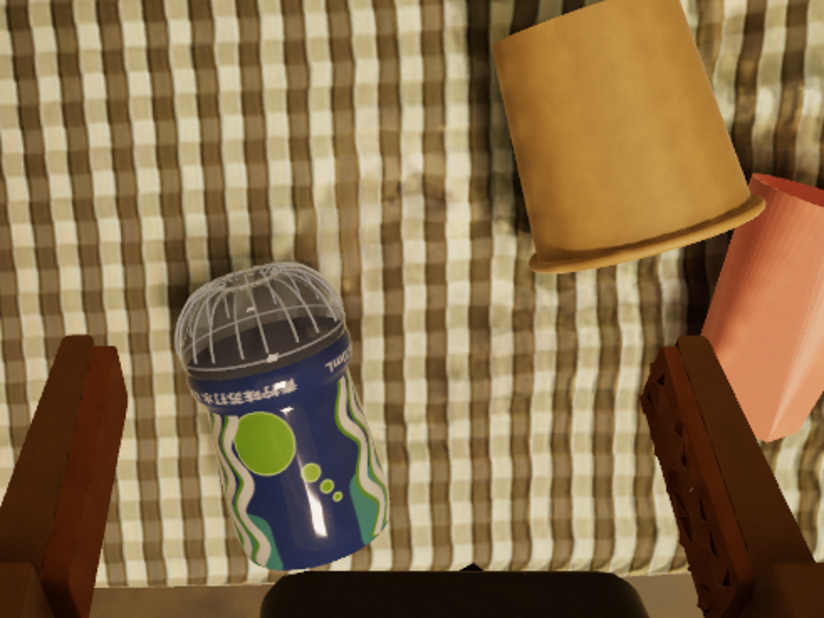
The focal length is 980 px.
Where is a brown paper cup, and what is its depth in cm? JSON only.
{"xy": [589, 155], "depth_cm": 34.9}
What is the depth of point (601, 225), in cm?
35.1
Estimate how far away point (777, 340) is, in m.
0.389
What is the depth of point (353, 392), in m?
0.403
